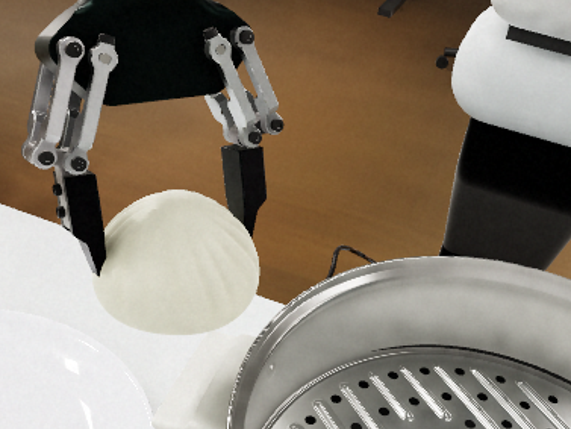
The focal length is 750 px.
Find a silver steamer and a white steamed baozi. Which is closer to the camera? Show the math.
Silver steamer: pixel (300, 346), depth ≈ 44.5 cm
White steamed baozi: pixel (146, 270), depth ≈ 32.8 cm
Compare the depths: 32.8 < 44.5
Closer to the camera: white steamed baozi
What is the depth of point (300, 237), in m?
2.140
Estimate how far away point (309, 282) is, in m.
1.978
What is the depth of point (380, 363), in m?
0.500
